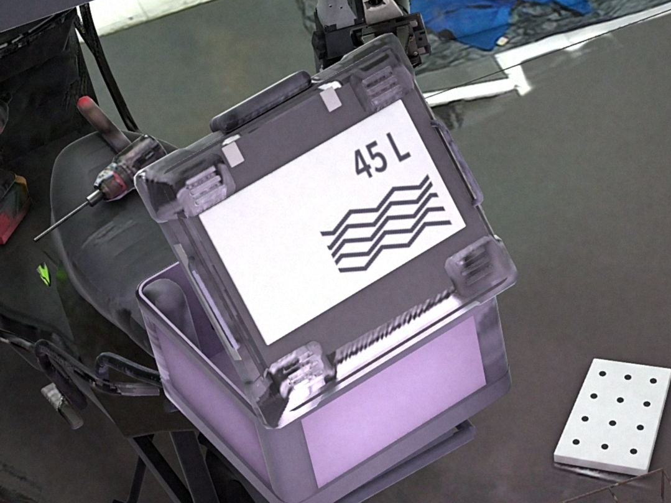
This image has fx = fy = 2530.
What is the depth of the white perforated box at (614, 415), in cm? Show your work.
True size ≈ 16.4 cm
Opposite edges: (574, 405), (659, 426)
Size in the image = √((659 − 574)² + (426 − 405)²) = 88 px
Distance = focal length × true size ÷ size in the image = 2530 × 16.4 ÷ 88 = 471.5 cm
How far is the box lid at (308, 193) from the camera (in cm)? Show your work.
True size ≈ 38.7 cm
Opposite edges: (254, 94), (396, 353)
Size in the image = √((396 − 254)² + (353 − 94)²) = 295 px
Distance = focal length × true size ÷ size in the image = 2530 × 38.7 ÷ 295 = 331.9 cm
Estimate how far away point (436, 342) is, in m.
3.456
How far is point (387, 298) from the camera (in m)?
3.321
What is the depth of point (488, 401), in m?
3.570
